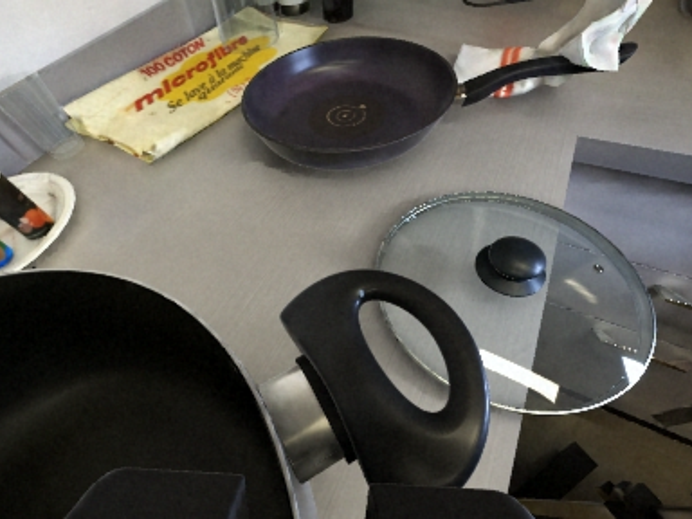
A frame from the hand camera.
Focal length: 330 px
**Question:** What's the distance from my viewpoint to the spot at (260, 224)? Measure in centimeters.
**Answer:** 41.4

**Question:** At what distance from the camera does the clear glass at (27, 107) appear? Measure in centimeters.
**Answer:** 43.7

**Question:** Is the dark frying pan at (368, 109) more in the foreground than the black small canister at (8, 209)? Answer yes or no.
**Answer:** No.

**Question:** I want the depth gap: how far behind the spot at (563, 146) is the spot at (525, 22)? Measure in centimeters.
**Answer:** 21.8

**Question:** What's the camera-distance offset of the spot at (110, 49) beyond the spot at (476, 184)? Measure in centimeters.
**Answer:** 13.4

